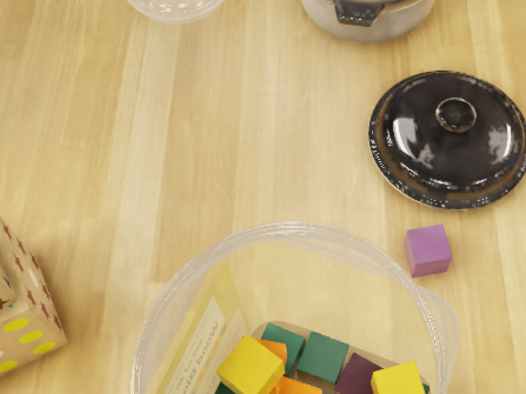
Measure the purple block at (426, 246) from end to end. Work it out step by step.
Real span ~ 3.3 cm
Endpoints: (423, 227), (431, 273)
Apparent span = sqrt((431 - 423)**2 + (273 - 227)**2) = 47 px
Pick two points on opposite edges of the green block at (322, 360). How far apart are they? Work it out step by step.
Real span ~ 3.2 cm
Endpoints: (313, 384), (331, 337)
Apparent span = sqrt((331 - 313)**2 + (384 - 337)**2) = 50 px
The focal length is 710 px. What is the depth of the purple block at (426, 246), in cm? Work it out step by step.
Distance from the camera = focal length * real span / apparent span = 710 * 3.3 / 47 = 49.9 cm
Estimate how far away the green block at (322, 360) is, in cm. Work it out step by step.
Distance from the camera = focal length * real span / apparent span = 710 * 3.2 / 50 = 45.4 cm
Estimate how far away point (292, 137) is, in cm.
54.3
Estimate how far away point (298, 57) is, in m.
0.582
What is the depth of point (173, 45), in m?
0.582
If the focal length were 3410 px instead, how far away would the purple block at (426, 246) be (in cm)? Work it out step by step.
Distance from the camera = focal length * real span / apparent span = 3410 * 3.3 / 47 = 239.4 cm
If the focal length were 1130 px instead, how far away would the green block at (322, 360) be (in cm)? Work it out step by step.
Distance from the camera = focal length * real span / apparent span = 1130 * 3.2 / 50 = 72.3 cm
